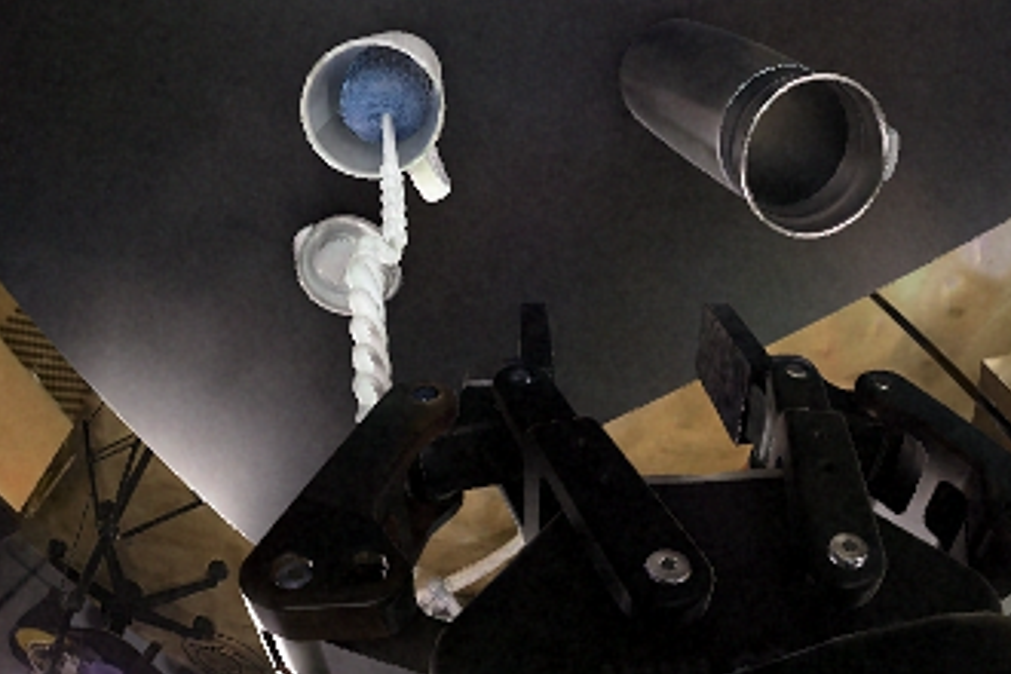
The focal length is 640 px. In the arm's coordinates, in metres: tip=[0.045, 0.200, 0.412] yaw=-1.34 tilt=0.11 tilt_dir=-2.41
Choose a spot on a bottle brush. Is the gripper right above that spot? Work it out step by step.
Bottle brush: at (387, 99)
Going straight down, the gripper lands at: (519, 93)
Error right in the image ≈ -0.090 m
Error up in the image ≈ 0.016 m
Image right, in the arm's axes = (cos(yaw), sin(yaw)) = (cos(-1.34), sin(-1.34)) = (0.229, -0.973)
Image up, in the arm's axes = (-sin(yaw), cos(yaw)) = (0.973, 0.229)
Move = error right × image right + error up × image up = -0.090 × (0.229, -0.973) + 0.016 × (0.973, 0.229) = (-0.005, 0.091) m
New position = tip + move = (0.045, 0.200) + (-0.005, 0.091) = (0.040, 0.291) m
Distance to move = √((-0.005)² + 0.091²) = 0.091 m
Lined up (within 0.02 m)? 0.091 ≥ 0.02, so no
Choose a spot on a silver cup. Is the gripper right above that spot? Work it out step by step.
Silver cup: at (831, 139)
Going straight down, the gripper lands at: (519, 93)
Error right in the image ≈ 0.165 m
Error up in the image ≈ 0.014 m (measured parallel to the ground, though from here the point appears below the landing spot)
Image right, in the arm's axes = (cos(yaw), sin(yaw)) = (cos(-1.34), sin(-1.34)) = (0.229, -0.973)
Image up, in the arm's axes = (-sin(yaw), cos(yaw)) = (0.973, 0.229)
Move = error right × image right + error up × image up = 0.165 × (0.229, -0.973) + 0.014 × (0.973, 0.229) = (0.051, -0.157) m
New position = tip + move = (0.045, 0.200) + (0.051, -0.157) = (0.096, 0.043) m
Distance to move = √(0.051² + (-0.157)²) = 0.165 m
Lined up (within 0.02 m)? 0.165 ≥ 0.02, so no
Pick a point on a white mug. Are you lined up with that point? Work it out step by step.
White mug: at (323, 124)
Going straight down, the gripper lands at: (519, 93)
Error right in the image ≈ -0.130 m
Error up in the image ≈ 0.005 m (measured parallel to the ground, though from here the point appears below the landing spot)
Image right, in the arm's axes = (cos(yaw), sin(yaw)) = (cos(-1.34), sin(-1.34)) = (0.229, -0.973)
Image up, in the arm's axes = (-sin(yaw), cos(yaw)) = (0.973, 0.229)
Move = error right × image right + error up × image up = -0.130 × (0.229, -0.973) + 0.005 × (0.973, 0.229) = (-0.025, 0.128) m
New position = tip + move = (0.045, 0.200) + (-0.025, 0.128) = (0.020, 0.328) m
Distance to move = √((-0.025)² + 0.128²) = 0.130 m
Lined up (within 0.02 m)? 0.130 ≥ 0.02, so no
